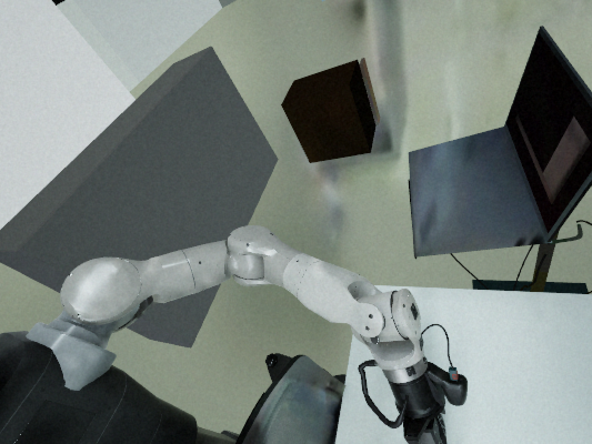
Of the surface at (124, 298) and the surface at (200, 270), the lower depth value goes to the surface at (124, 298).
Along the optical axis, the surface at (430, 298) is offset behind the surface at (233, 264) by 11.4 cm.
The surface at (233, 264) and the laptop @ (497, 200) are 59.3 cm apart.
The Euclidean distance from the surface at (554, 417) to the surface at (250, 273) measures 60.2 cm.
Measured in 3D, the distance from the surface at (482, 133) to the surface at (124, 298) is 90.8 cm.
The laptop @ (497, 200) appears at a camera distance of 67.9 cm.
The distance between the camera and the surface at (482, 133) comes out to 80.8 cm.
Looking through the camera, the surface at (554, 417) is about 53.2 cm away.
